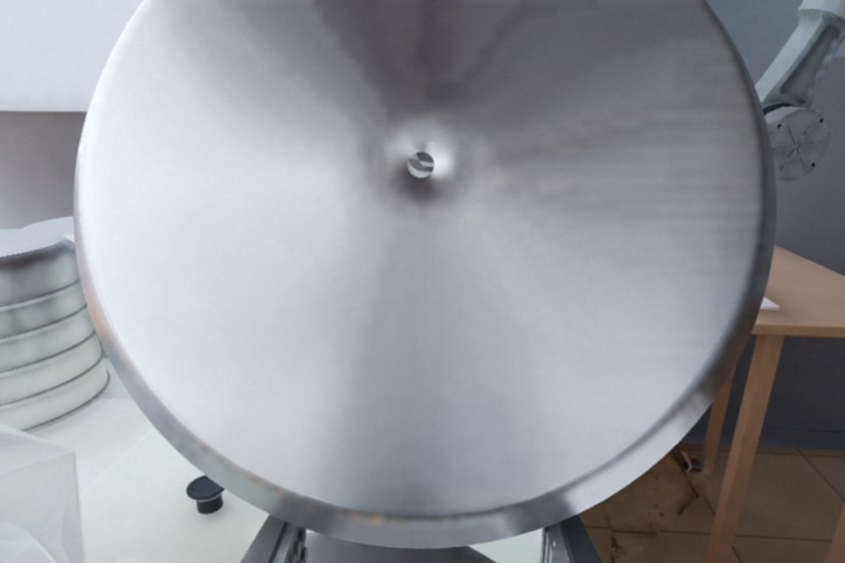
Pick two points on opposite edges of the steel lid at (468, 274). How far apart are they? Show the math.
True size ≈ 13.3 cm
Endpoints: (79, 274), (769, 274)
Apparent size = 769 - 79 = 690 px
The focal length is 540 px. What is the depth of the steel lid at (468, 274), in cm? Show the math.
Distance from the camera = focal length × true size / apparent size = 540 × 13.3 / 690 = 10.4 cm
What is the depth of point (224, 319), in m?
0.103
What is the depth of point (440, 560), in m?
0.205
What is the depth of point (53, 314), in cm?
43.4
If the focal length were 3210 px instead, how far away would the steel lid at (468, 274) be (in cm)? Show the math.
Distance from the camera = focal length × true size / apparent size = 3210 × 13.3 / 690 = 61.9 cm
